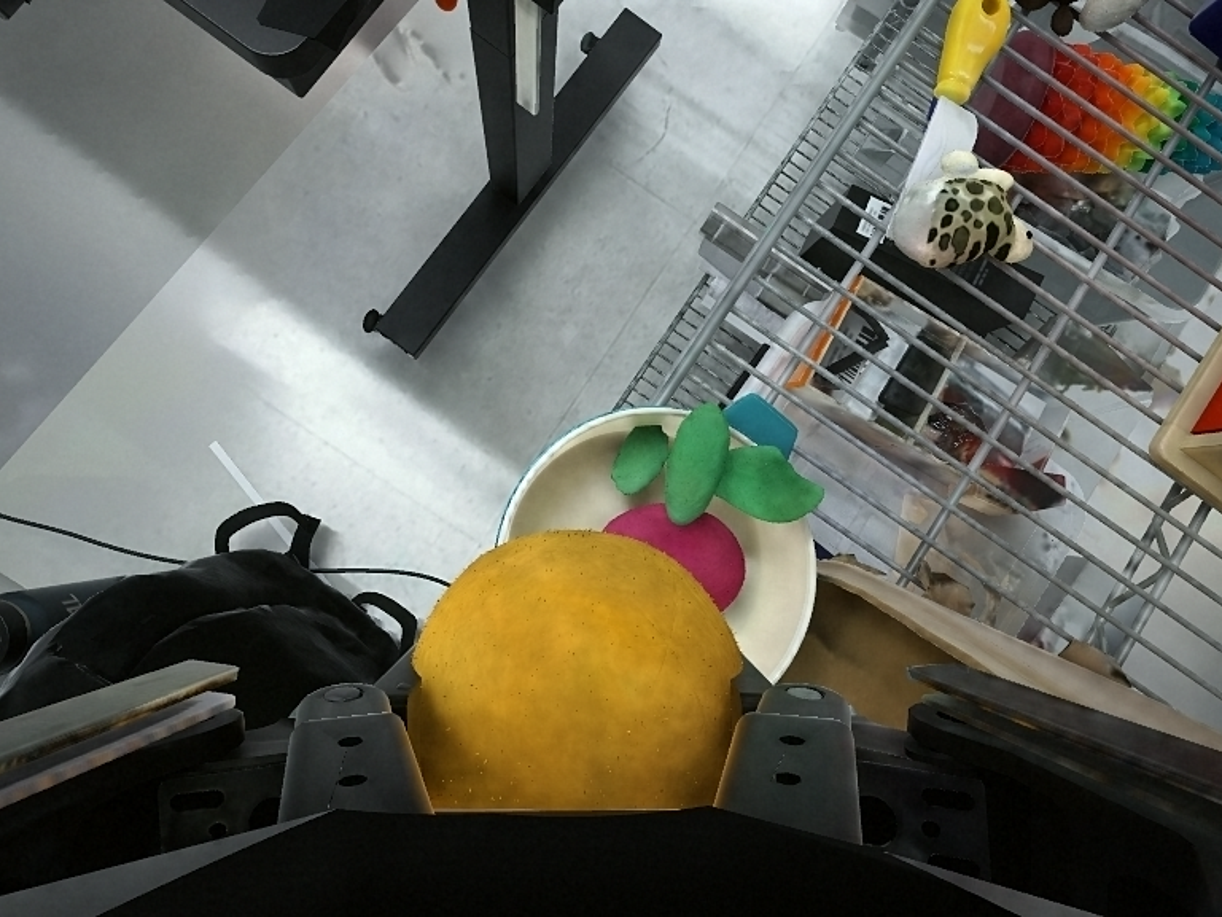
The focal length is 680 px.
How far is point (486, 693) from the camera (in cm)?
10.4
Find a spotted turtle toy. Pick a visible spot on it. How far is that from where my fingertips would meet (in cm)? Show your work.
Where the fingertips would meet: pixel (573, 686), depth ≈ 14.3 cm
Spotted turtle toy: pixel (977, 206), depth ≈ 31.2 cm
Ahead = object depth − fingertip depth = 31.2 − 14.3 = 16.9 cm
Right of the fingertips ≈ 18.4 cm
Down from the fingertips ≈ -16.3 cm
Distance = √(ahead² + right² + down²) = √(16.9² + 18.4² + (-16.3)²) = 29.8 cm
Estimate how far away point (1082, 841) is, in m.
0.069
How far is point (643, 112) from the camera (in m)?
1.110
